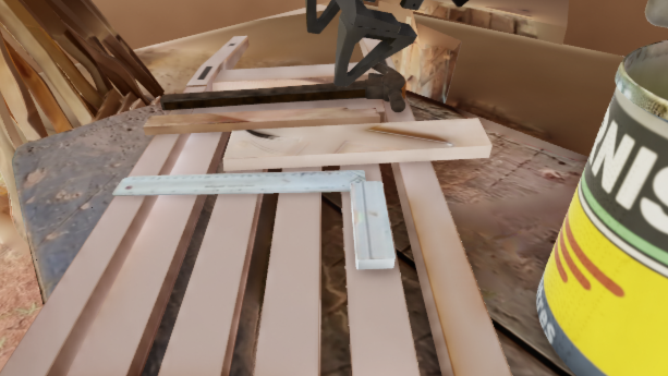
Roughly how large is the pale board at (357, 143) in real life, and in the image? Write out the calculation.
Physical size ≈ 30.0 cm
Edges: (225, 150), (487, 137)
Size in the image = √((487 - 225)² + (150 - 137)²) = 262 px
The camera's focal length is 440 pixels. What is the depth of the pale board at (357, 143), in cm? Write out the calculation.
Depth = focal length · physical size / size in the image = 440 · 30.0 / 262 = 50.4 cm
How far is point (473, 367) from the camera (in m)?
0.285
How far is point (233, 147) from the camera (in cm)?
51.8
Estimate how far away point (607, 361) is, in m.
0.283
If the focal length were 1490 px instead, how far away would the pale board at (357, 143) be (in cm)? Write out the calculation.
Depth = focal length · physical size / size in the image = 1490 · 30.0 / 262 = 170.6 cm
